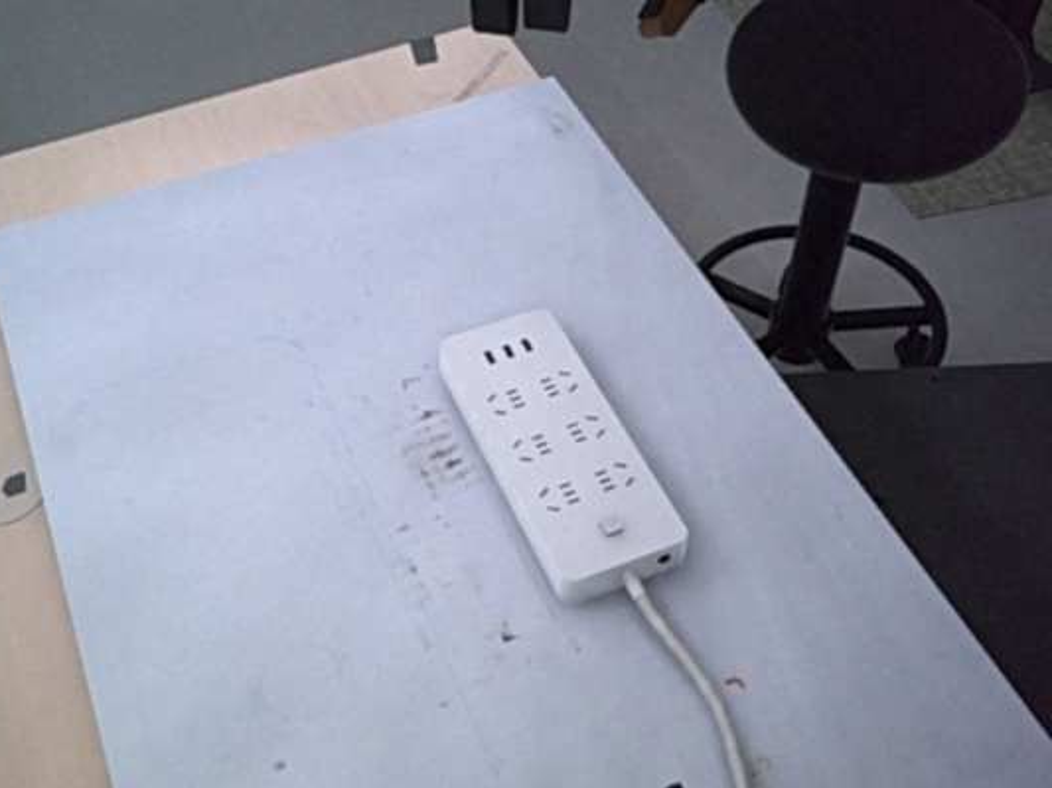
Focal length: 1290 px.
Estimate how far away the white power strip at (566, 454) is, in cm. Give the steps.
Physical size ~ 8.9 cm
Endpoints: (502, 489), (621, 426)
Apparent size = sqrt((621 - 502)**2 + (489 - 426)**2) = 135 px
Depth = focal length * physical size / apparent size = 1290 * 8.9 / 135 = 85.0 cm
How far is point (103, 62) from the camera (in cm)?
227.7
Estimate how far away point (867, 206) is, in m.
1.96
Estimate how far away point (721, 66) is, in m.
2.19
